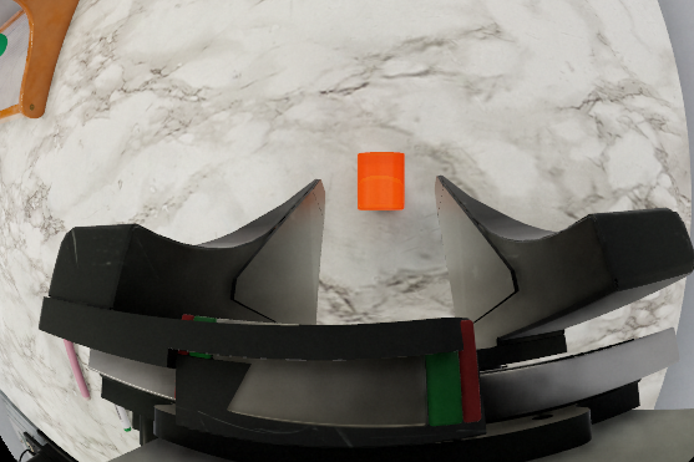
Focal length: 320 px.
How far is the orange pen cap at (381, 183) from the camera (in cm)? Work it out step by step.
Physical span ≈ 3.1 cm
Opposite edges: (381, 151), (381, 210)
Span in the image = 210 - 151 = 59 px
Distance = focal length * physical span / span in the image = 320 * 3.1 / 59 = 16.8 cm
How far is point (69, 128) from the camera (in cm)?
18.2
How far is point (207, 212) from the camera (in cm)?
18.1
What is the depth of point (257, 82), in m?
0.181
